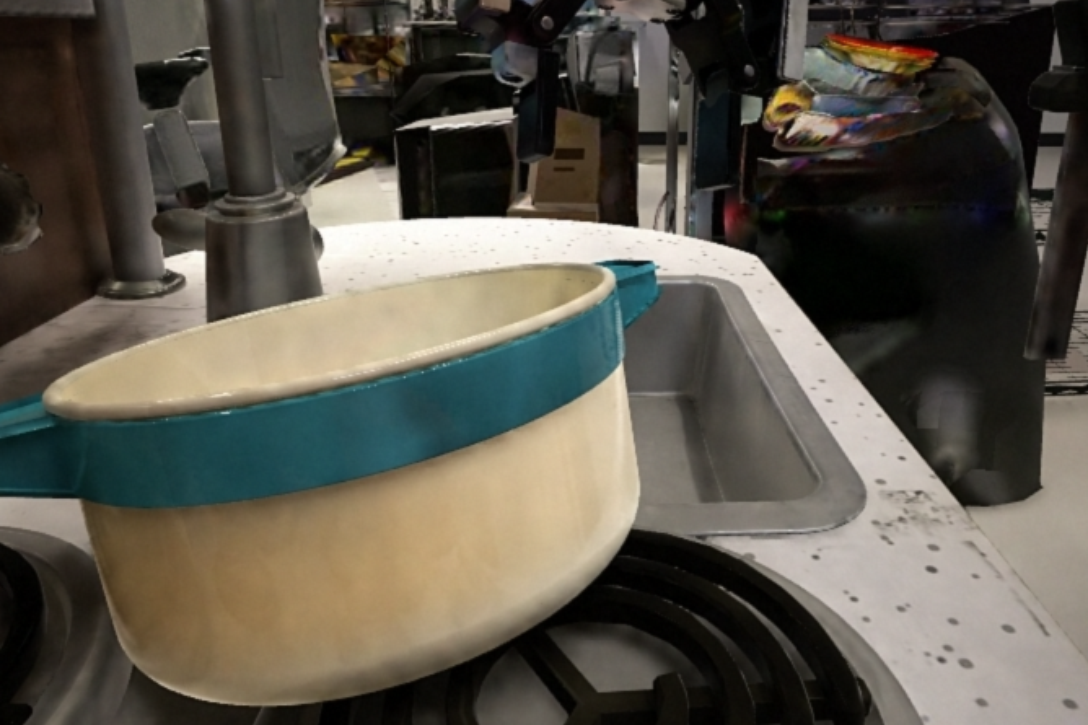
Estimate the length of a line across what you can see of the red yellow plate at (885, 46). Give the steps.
True size ≈ 13.6 cm
Edges: (824, 36), (936, 57)
Size in the image = √((936 − 824)² + (57 − 36)²) = 114 px
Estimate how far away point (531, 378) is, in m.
0.14
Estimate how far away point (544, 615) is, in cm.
15.0
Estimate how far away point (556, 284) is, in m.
0.22
